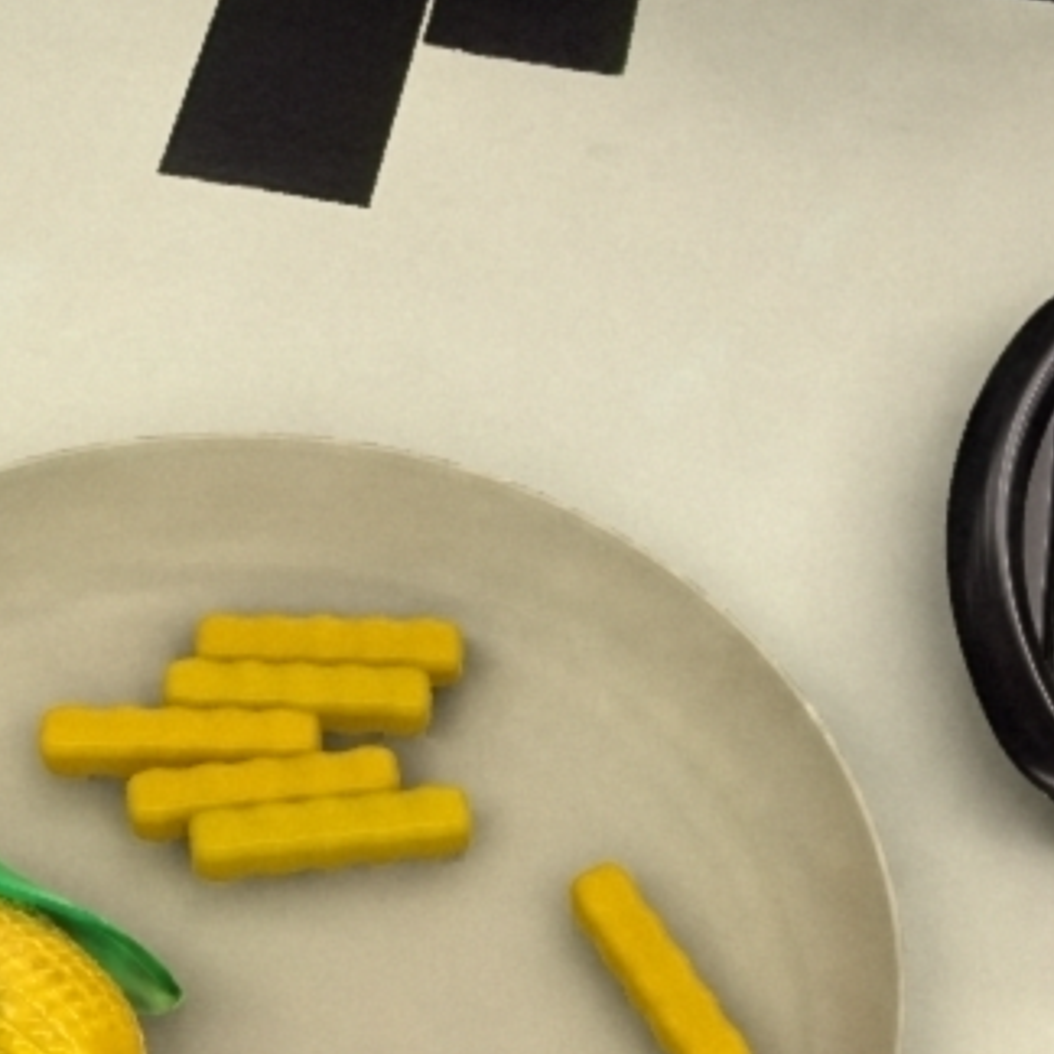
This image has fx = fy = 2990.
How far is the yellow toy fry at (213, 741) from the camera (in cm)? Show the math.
Real span: about 5.5 cm
Edge pixels: (39, 741), (322, 741)
Span in the image = 322 - 39 = 283 px
Distance from the camera = focal length * real span / span in the image = 2990 * 5.5 / 283 = 58.1 cm
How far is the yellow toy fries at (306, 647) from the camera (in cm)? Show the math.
Real span: about 5.3 cm
Edge pixels: (195, 644), (461, 653)
Span in the image = sqrt((461 - 195)^2 + (653 - 644)^2) = 266 px
Distance from the camera = focal length * real span / span in the image = 2990 * 5.3 / 266 = 59.6 cm
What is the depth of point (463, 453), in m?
0.658
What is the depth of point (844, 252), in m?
0.704
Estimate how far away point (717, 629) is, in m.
0.594
